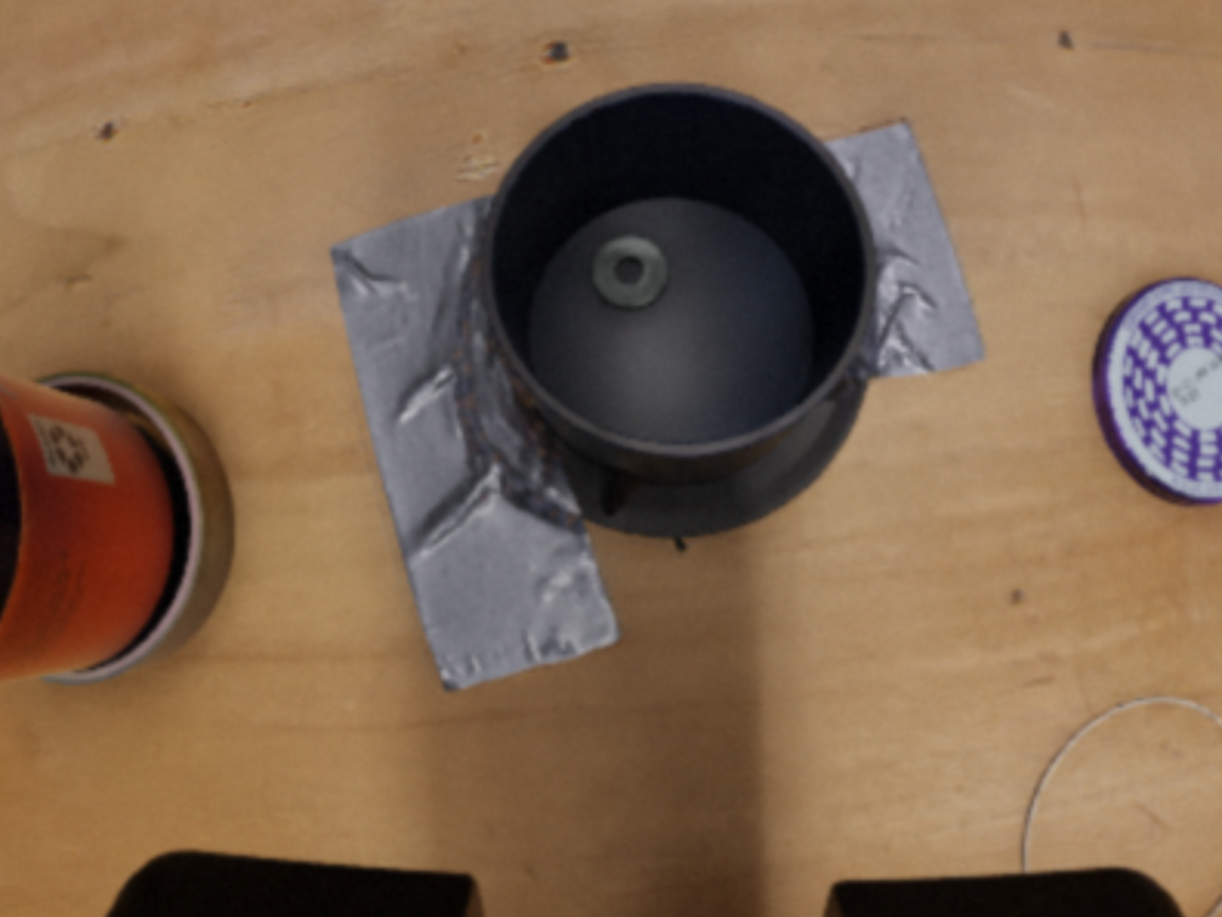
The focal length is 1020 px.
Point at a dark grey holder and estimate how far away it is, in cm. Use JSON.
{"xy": [692, 424], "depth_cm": 26.0}
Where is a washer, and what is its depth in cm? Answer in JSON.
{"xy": [643, 248], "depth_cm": 25.6}
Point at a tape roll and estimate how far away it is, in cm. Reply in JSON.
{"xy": [211, 486], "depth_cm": 24.9}
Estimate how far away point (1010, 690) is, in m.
0.263
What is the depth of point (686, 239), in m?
0.261
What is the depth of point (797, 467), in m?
0.259
